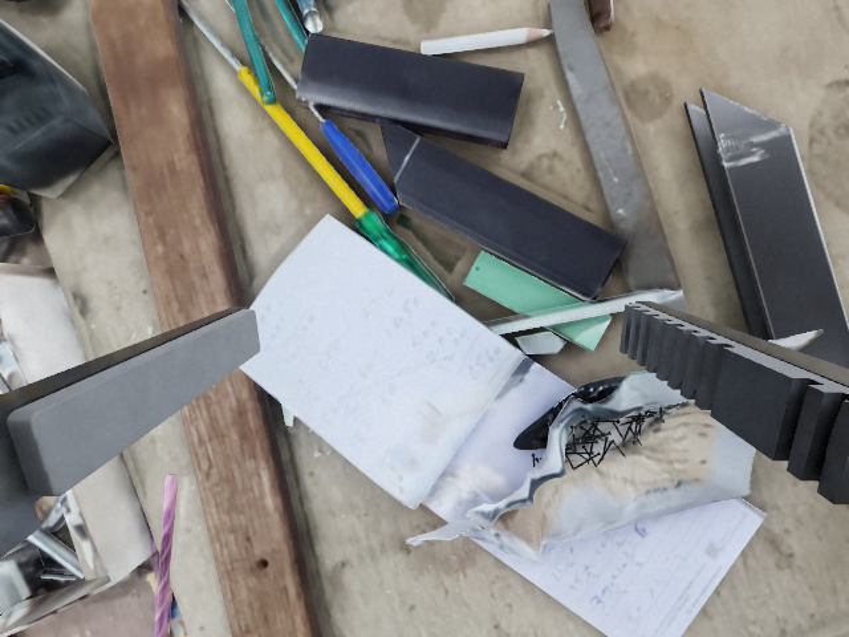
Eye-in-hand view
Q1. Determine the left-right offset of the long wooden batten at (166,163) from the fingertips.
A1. Left: 0.167 m

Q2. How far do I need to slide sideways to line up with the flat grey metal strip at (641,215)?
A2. Right: 0.119 m

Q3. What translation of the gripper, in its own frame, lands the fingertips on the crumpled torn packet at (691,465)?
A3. Right: 0.134 m, down: 0.097 m, forward: 0.083 m

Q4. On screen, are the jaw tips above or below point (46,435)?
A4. Above

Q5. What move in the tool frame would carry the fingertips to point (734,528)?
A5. Right: 0.166 m, down: 0.139 m, forward: 0.086 m

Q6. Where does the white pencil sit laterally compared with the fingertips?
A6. Right: 0.023 m

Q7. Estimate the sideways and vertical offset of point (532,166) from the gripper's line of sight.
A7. Right: 0.057 m, up: 0.059 m

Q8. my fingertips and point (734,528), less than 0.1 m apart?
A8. No

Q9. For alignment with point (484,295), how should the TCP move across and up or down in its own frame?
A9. Right: 0.029 m, down: 0.017 m

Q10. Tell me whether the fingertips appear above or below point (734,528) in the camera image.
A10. Above

